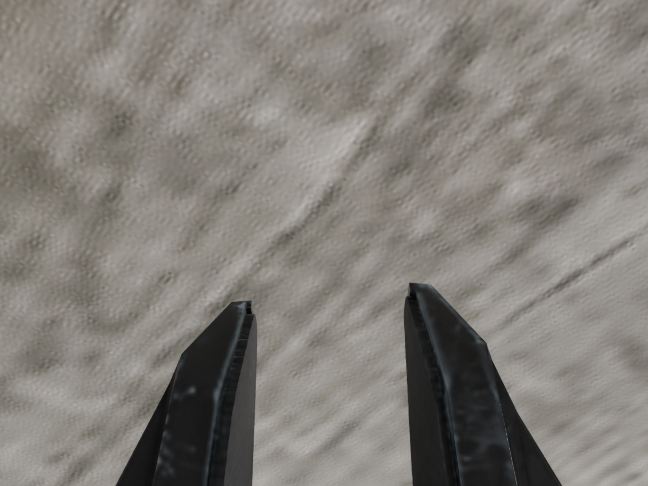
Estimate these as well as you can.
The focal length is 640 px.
the surface at [421, 339] z distance from camera: 0.090 meters
nearer the camera, the surface at [444, 302] or the surface at [136, 485]: the surface at [136, 485]
Euclidean distance the surface at [467, 456] to the surface at [243, 364]: 0.034 meters
larger camera distance the surface at [416, 354] or the surface at [467, 456]: the surface at [416, 354]
the surface at [421, 339] ↔ the surface at [416, 354] distance: 0.003 meters
